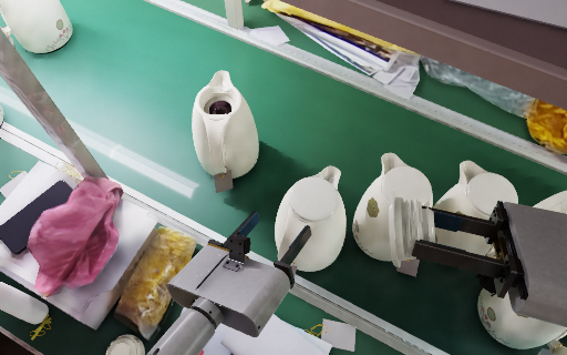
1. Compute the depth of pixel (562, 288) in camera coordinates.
I'd estimate 45.2 cm.
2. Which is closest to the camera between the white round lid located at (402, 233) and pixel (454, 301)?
That's the white round lid located at (402, 233).
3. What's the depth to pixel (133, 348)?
I'd say 89.1 cm.
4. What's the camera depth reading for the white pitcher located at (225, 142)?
Estimated at 95.8 cm.
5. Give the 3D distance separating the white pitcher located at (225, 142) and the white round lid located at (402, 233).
About 52.9 cm.
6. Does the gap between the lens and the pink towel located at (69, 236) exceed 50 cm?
yes
